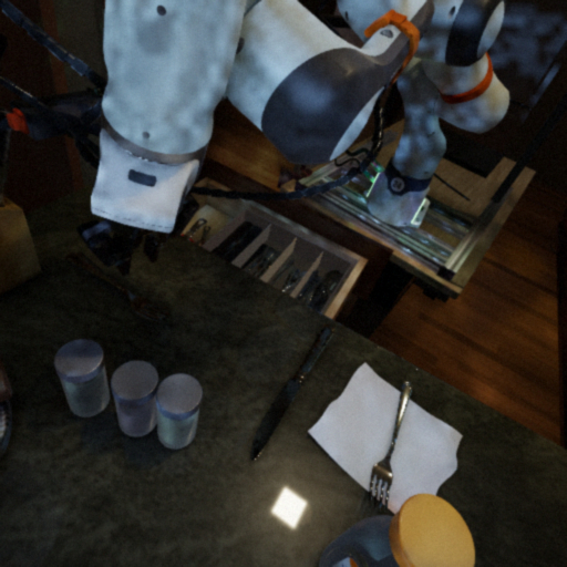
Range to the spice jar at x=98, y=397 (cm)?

41.4

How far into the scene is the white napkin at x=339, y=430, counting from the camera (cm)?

48.7

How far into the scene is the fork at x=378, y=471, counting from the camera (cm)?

45.8

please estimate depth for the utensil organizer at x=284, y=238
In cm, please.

91.9

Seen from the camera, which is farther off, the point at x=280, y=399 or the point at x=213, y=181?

point at x=213, y=181

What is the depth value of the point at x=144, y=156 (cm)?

30.7

